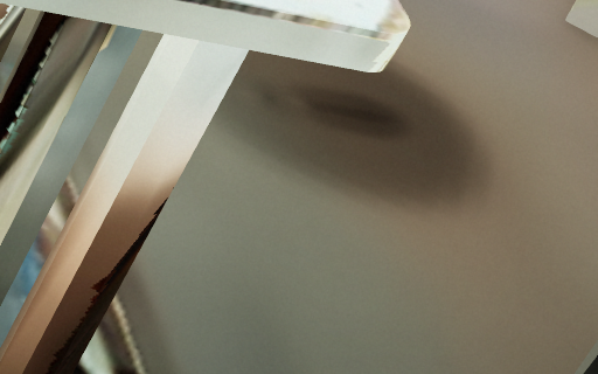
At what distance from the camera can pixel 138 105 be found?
92.0cm

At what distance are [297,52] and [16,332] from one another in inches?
7.76

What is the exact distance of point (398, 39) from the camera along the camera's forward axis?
0.878 meters

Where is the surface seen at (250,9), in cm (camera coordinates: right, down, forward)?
(-1.7, -6.3, 84.3)

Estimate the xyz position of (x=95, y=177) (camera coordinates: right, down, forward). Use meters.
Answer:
(-0.081, -0.004, 0.942)

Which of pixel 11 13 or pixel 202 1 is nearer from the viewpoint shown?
pixel 202 1

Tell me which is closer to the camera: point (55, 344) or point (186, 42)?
point (186, 42)

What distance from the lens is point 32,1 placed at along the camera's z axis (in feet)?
2.654

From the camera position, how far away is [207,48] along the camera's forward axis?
0.897m

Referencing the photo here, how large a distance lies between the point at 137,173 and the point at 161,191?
0.015 meters

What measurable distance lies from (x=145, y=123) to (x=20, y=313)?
11.7 centimetres

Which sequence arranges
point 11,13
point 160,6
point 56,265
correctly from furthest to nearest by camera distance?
point 11,13 → point 56,265 → point 160,6

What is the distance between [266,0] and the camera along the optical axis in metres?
0.850

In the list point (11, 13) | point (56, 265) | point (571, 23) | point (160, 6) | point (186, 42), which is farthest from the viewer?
point (571, 23)

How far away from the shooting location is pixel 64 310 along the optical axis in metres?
0.964

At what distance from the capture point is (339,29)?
863 millimetres

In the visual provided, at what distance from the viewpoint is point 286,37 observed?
0.857m

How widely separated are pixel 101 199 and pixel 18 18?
0.166 m

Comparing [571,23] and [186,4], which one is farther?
[571,23]

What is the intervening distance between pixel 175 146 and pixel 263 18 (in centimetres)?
9.3

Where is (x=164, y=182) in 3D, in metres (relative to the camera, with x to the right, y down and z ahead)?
(-0.053, -0.002, 0.934)

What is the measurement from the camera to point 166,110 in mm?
912

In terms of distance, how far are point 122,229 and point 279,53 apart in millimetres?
122
